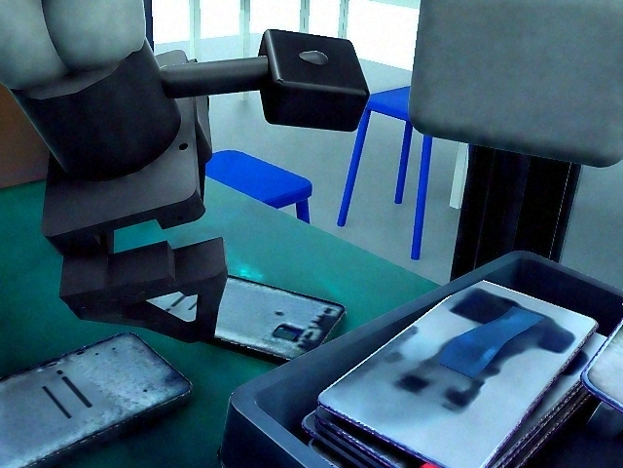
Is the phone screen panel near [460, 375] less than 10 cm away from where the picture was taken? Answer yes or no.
No
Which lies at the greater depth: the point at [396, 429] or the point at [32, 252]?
The point at [32, 252]
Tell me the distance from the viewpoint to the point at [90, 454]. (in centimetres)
36.1 cm
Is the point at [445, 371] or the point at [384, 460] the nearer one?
The point at [384, 460]
